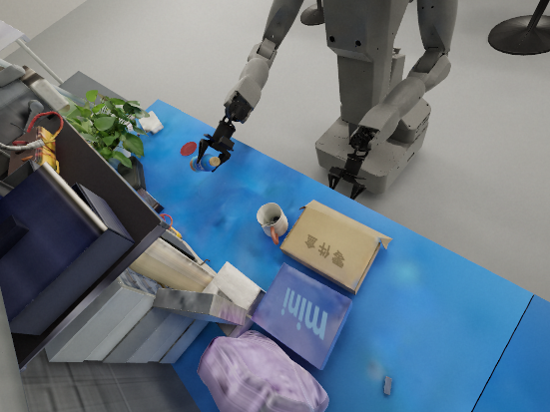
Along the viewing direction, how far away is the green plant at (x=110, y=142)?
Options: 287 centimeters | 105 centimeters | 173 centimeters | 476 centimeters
105 centimeters
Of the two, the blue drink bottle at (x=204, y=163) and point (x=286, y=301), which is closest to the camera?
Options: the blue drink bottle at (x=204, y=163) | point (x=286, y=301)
point (x=286, y=301)
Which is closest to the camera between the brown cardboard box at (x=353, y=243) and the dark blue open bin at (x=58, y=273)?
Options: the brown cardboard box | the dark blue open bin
the dark blue open bin
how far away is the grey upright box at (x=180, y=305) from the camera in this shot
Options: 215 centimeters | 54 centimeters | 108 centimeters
54 centimeters
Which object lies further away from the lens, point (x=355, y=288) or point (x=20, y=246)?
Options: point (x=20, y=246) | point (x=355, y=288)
point (x=355, y=288)
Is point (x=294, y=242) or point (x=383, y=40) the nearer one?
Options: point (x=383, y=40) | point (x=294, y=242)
point (x=294, y=242)
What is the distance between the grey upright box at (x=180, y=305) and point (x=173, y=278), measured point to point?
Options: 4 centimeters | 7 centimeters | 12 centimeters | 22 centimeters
12 centimeters
